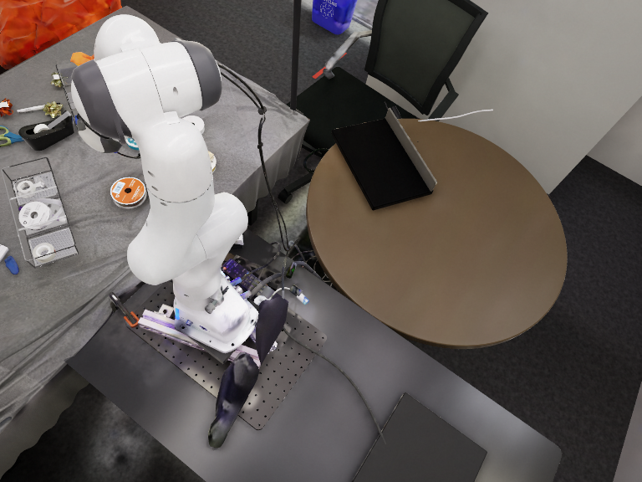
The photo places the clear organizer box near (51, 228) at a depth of one hundred thirty-six centimetres.
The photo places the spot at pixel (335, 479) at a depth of one hundred fourteen centimetres.
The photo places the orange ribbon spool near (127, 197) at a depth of one hundred forty-three centimetres.
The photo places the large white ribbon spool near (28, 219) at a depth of one hundred thirty-four centimetres.
